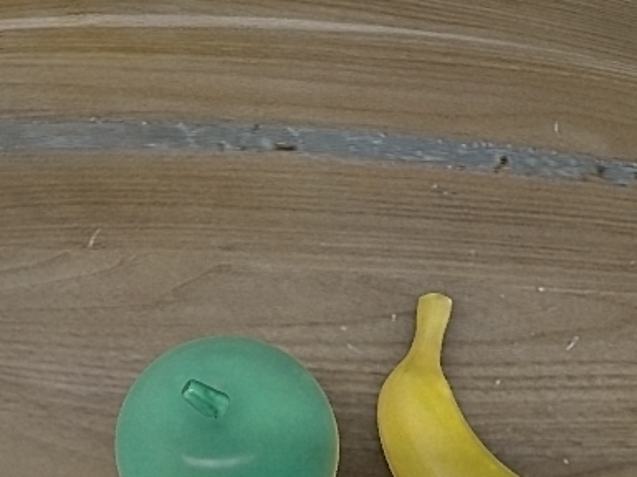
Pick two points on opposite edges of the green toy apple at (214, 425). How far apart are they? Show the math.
Physical span ≈ 6.6 cm
Edge pixels: (127, 394), (337, 469)
Apparent span = √((337 - 127)² + (469 - 394)²) = 223 px
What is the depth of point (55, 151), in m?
0.314
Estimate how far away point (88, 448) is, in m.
0.243
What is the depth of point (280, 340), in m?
0.269
